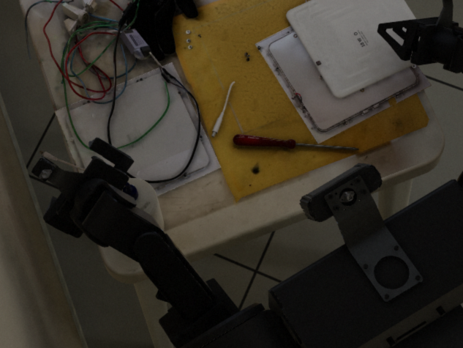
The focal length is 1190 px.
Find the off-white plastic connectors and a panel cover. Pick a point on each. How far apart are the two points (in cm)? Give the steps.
Off-white plastic connectors: pixel (77, 16), depth ≈ 211.5 cm
Panel cover: pixel (333, 17), depth ≈ 207.7 cm
Difference in the image plane ≈ 44.9 cm
Depth difference = 211.5 - 207.7 = 3.8 cm
Distance = √(difference in the image plane² + depth difference²) = √(44.9² + 3.8²) = 45.1 cm
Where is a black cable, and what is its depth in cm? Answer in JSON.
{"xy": [127, 13], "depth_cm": 210.8}
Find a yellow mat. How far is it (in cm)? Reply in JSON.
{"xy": [217, 50], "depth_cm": 209.0}
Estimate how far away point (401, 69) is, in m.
2.028
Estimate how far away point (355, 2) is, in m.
2.084
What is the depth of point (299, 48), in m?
2.069
